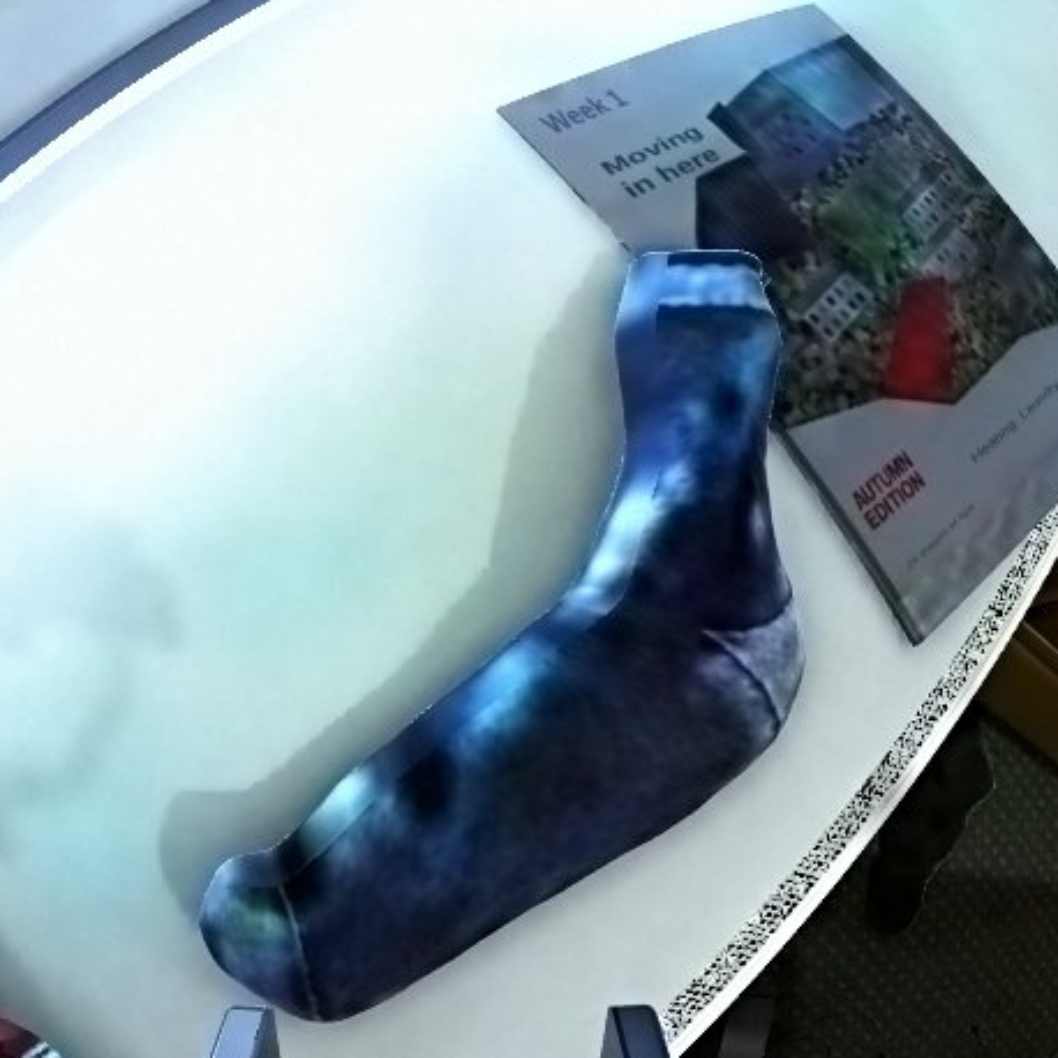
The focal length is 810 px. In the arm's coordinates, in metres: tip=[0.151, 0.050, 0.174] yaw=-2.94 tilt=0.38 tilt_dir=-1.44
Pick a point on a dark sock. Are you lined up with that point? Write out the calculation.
Dark sock: pixel (421, 837)
Spot straight below the gripper: (426, 901)
Gap right in the picture ≈ -0.002 m
Gap up in the picture ≈ 0.021 m
Picture right, in the arm's axes = (cos(yaw), sin(yaw)) = (cos(-2.94), sin(-2.94)) = (-0.980, -0.200)
Picture up, in the arm's axes = (-sin(yaw), cos(yaw)) = (0.200, -0.980)
Move = gap right × picture right + gap up × picture up = -0.002 × (-0.980, -0.200) + 0.021 × (0.200, -0.980) = (0.006, -0.020) m
New position = tip + move = (0.151, 0.050) + (0.006, -0.020) = (0.157, 0.030) m
Length of the move = √(0.006² + (-0.020)²) = 0.021 m
Lined up (within 0.02 m)? 0.021 ≥ 0.02, so no
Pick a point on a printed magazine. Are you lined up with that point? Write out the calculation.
Printed magazine: pixel (973, 377)
Spot straight below the gripper: (426, 901)
Gap right in the picture ≈ 0.234 m
Gap up in the picture ≈ 0.198 m
Picture right, in the arm's axes = (cos(yaw), sin(yaw)) = (cos(-2.94), sin(-2.94)) = (-0.980, -0.200)
Picture up, in the arm's axes = (-sin(yaw), cos(yaw)) = (0.200, -0.980)
Move = gap right × picture right + gap up × picture up = 0.234 × (-0.980, -0.200) + 0.198 × (0.200, -0.980) = (-0.190, -0.241) m
New position = tip + move = (0.151, 0.050) + (-0.190, -0.241) = (-0.039, -0.191) m
Length of the move = √((-0.190)² + (-0.241)²) = 0.307 m
Lined up (within 0.02 m)? 0.307 ≥ 0.02, so no
